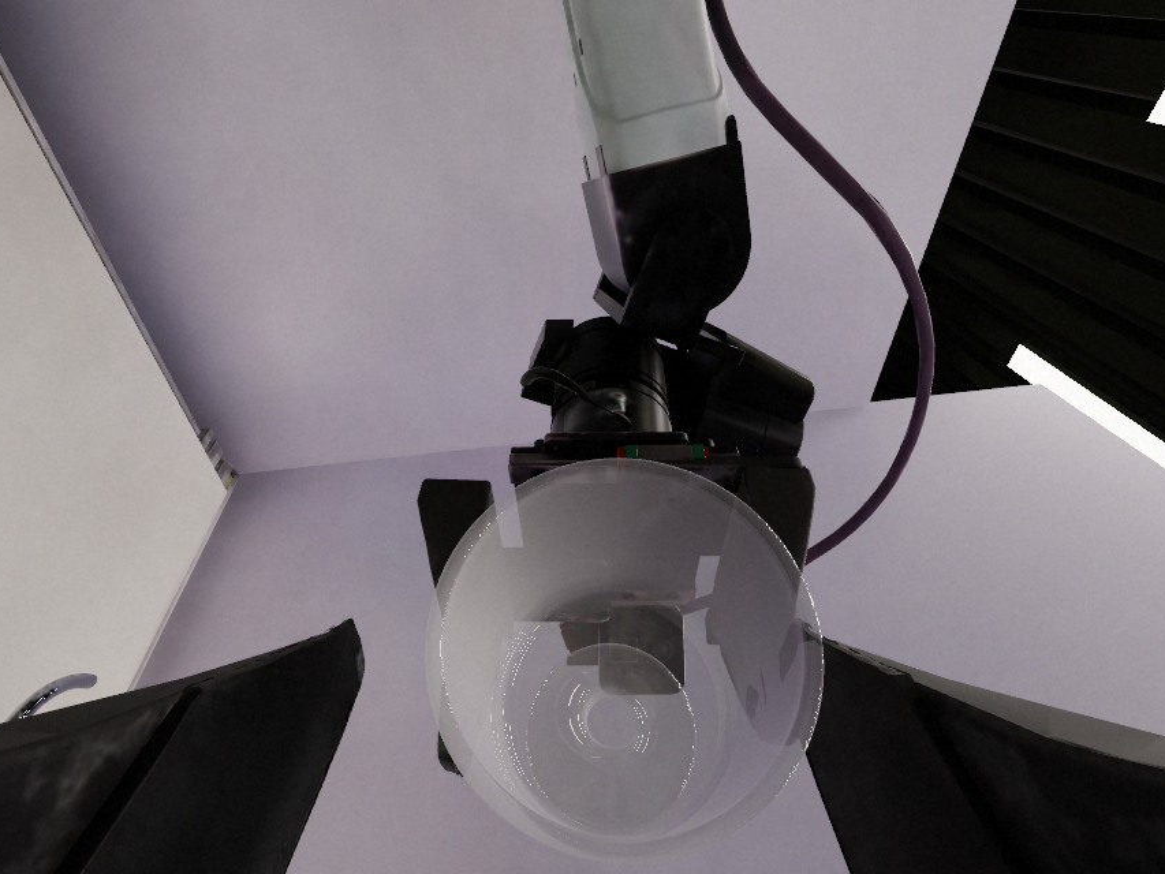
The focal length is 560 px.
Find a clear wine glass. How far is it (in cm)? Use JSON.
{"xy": [637, 658], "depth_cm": 16.4}
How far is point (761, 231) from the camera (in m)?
0.689
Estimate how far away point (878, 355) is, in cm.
83.8
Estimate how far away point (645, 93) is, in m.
0.214
